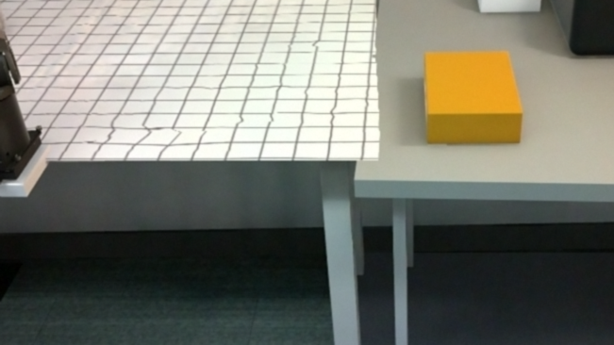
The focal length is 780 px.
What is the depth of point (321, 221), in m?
1.976
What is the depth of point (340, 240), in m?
1.273
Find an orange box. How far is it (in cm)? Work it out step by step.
Location: (471, 115)
Edge pixels: (425, 98), (518, 96)
Apparent size = sqrt((518 - 425)^2 + (98 - 96)^2) = 93 px
True size: about 13.1 cm
Distance = focal length * true size / apparent size = 780 * 13.1 / 93 = 109.9 cm
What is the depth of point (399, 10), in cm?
147.4
